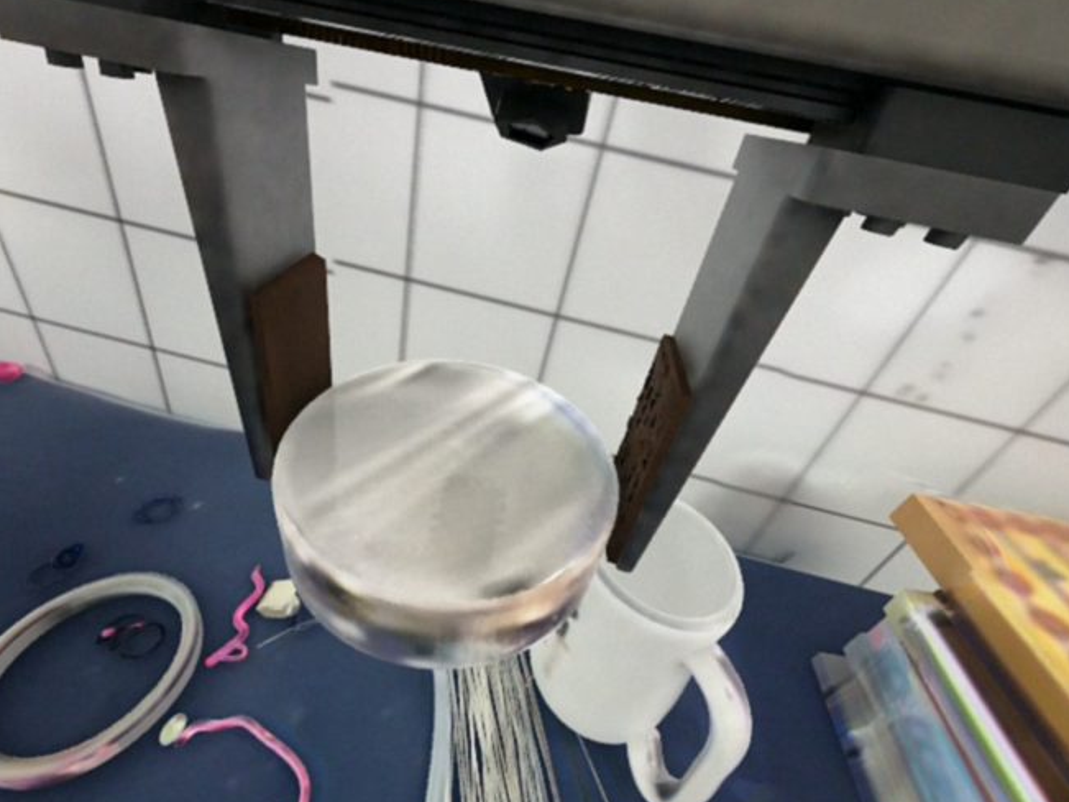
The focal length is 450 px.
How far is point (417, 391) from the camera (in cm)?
12.2
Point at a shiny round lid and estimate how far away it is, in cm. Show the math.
Pixel: (477, 534)
Opposite edges: (275, 515), (615, 515)
Span in the image = 615 - 275 = 340 px
Physical span: about 6.7 cm
Depth = focal length * physical span / span in the image = 450 * 6.7 / 340 = 8.9 cm
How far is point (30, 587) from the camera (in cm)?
24.7
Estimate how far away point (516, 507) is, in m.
0.094
